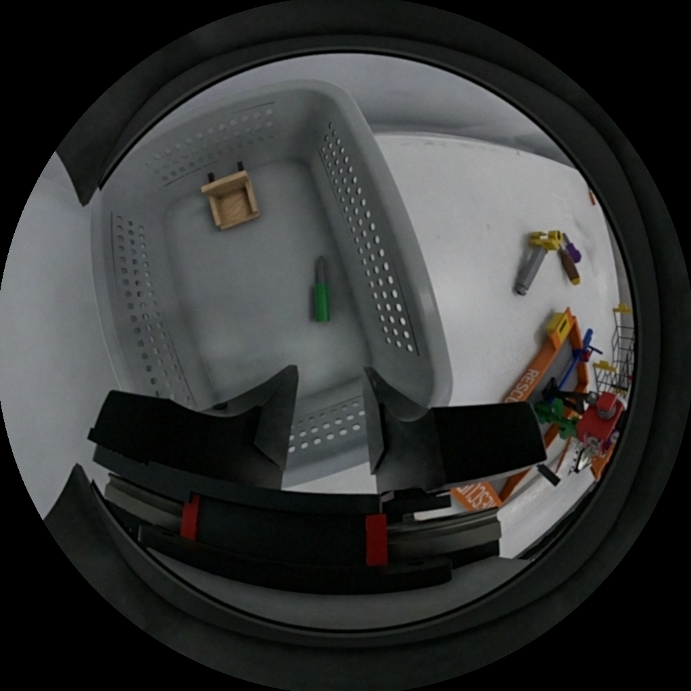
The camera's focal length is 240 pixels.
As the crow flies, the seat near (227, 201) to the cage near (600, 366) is 31.6 inches.
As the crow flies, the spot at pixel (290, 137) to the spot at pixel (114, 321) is 9.9 inches.
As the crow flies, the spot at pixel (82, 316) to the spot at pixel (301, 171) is 13.5 inches.
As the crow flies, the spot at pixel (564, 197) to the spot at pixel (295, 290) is 24.5 inches.
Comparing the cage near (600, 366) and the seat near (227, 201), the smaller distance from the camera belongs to the seat.
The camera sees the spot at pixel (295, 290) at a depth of 9.9 inches.
